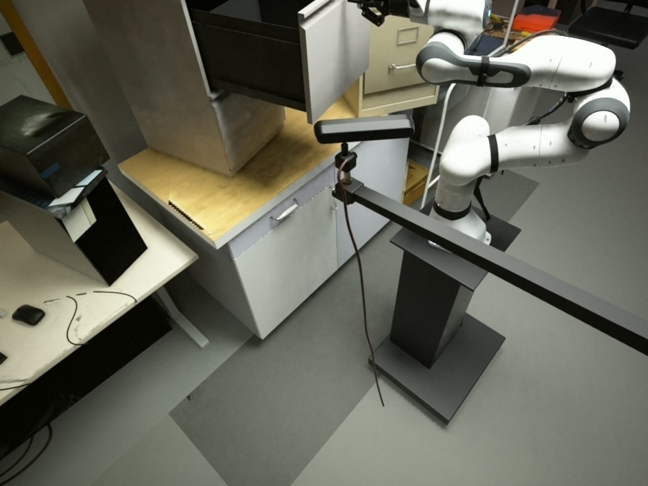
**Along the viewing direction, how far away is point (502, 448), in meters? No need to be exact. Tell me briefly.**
About 1.8 m.

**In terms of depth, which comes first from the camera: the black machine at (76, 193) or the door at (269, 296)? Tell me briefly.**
It's the black machine.

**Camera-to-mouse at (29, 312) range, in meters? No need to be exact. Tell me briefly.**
Around 1.4 m.

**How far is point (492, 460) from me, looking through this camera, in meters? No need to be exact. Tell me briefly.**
It's about 1.7 m away.

